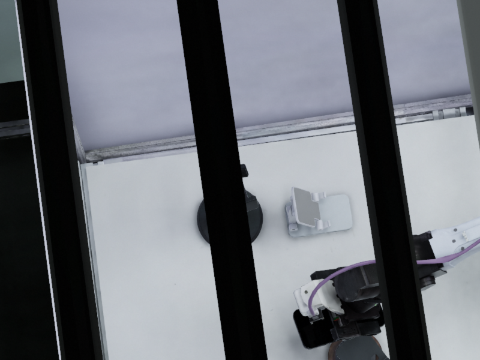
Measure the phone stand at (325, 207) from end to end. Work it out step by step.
Physical size ~ 11.5 cm
Opposite edges: (285, 213), (349, 204)
Apparent size = sqrt((349 - 285)**2 + (213 - 204)**2) = 65 px
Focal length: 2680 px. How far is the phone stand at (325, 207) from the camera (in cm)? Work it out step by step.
Distance = focal length * physical size / apparent size = 2680 * 11.5 / 65 = 474.2 cm
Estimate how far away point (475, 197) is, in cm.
469.9
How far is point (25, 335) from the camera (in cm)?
557.4
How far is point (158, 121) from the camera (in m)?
4.604
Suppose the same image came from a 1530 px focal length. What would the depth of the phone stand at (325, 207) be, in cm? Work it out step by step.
Distance = focal length * physical size / apparent size = 1530 * 11.5 / 65 = 270.7 cm
